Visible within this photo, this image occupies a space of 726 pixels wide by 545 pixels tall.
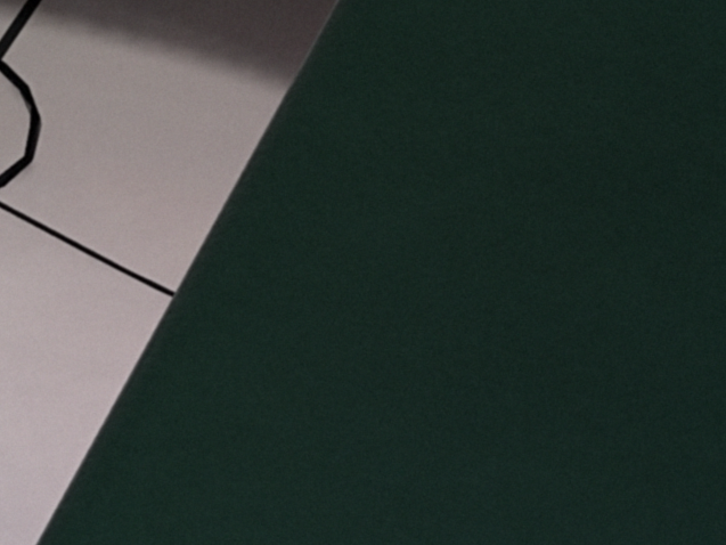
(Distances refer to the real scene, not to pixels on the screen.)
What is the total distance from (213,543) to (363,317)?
4.4cm

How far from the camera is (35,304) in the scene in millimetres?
1523

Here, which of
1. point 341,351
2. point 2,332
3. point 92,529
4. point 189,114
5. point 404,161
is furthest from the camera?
point 189,114

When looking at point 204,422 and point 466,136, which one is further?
point 466,136

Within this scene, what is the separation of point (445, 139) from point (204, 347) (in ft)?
0.173

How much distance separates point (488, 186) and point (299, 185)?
24mm

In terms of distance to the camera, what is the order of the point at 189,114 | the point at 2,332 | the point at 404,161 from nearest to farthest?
the point at 404,161
the point at 2,332
the point at 189,114

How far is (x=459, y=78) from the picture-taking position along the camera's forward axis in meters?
0.445

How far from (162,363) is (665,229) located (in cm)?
6.9

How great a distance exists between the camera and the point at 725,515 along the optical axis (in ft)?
1.260

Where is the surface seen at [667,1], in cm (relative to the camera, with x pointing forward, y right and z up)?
(46.2, 4.2, 3.7)

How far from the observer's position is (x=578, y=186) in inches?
16.88

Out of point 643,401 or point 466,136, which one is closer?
point 643,401

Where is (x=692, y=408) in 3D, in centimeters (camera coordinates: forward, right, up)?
(39.8, 3.9, -1.6)

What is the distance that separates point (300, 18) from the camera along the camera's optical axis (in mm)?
1709

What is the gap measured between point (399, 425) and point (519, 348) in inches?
0.83

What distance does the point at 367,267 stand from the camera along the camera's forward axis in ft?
1.356

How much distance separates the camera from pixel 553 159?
0.433m

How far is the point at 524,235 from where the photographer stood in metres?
0.420

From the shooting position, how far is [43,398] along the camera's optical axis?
1.475 meters

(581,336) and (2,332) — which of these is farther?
(2,332)

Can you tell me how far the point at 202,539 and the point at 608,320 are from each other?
64mm

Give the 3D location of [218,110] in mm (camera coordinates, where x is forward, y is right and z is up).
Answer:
(1645, -72, 80)
